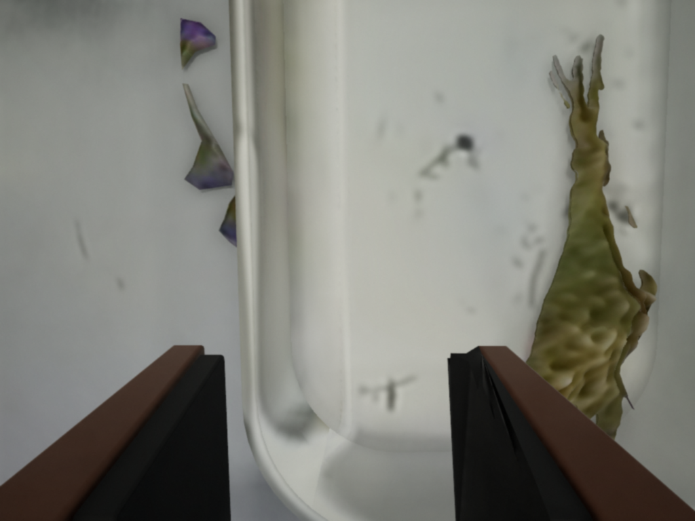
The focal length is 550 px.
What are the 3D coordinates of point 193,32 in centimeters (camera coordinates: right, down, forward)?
(-5.7, -8.4, 20.1)

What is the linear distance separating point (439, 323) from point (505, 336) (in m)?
0.027

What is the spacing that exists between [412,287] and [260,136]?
3.35 inches

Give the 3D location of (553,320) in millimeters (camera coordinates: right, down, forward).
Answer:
(74, 22, 197)

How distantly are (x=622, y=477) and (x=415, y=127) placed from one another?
17.8cm

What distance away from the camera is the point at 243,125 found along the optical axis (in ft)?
0.501

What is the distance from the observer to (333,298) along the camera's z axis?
21.3cm

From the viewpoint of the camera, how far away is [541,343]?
0.199 metres

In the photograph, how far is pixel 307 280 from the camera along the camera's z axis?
21.2 cm

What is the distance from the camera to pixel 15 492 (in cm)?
4.0

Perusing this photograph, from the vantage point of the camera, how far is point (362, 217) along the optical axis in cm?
21.0

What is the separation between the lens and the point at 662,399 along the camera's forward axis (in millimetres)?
203

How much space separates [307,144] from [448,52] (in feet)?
0.208

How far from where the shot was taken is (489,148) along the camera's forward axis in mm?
209

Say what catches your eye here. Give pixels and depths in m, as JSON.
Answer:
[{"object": "loose floret", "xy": [205, 168], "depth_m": 0.206}]
